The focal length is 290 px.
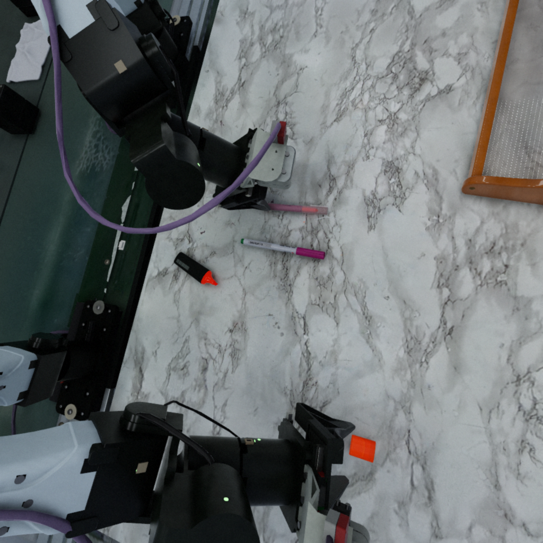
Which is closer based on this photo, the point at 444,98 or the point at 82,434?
the point at 82,434

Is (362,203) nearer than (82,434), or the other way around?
(82,434)

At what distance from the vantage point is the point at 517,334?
38.2cm

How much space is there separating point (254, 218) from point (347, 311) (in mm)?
219

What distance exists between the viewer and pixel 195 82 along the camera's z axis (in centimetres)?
62.3

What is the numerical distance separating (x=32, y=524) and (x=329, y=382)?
1.104 ft

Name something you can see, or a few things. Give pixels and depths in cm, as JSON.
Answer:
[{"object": "white pen", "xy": [248, 242], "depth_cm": 49.1}, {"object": "black highlighter pen", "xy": [195, 270], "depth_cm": 50.2}, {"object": "orange pen cap", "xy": [356, 449], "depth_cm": 39.0}, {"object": "rag", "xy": [31, 41], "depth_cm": 74.5}]

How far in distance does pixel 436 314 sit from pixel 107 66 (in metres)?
0.474

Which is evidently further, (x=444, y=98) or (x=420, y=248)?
(x=444, y=98)

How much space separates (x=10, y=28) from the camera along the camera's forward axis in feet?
2.612

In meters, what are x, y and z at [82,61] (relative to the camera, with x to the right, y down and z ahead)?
(-0.169, -0.188, 0.263)

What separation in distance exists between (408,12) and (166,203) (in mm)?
553

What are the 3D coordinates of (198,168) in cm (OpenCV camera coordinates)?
(-7.1, -9.9, 28.3)

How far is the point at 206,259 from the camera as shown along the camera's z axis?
20.38 inches

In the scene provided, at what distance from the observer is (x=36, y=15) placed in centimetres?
77.1

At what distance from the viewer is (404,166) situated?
460 millimetres

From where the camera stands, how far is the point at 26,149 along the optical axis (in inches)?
27.29

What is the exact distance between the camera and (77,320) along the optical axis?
1.801 ft
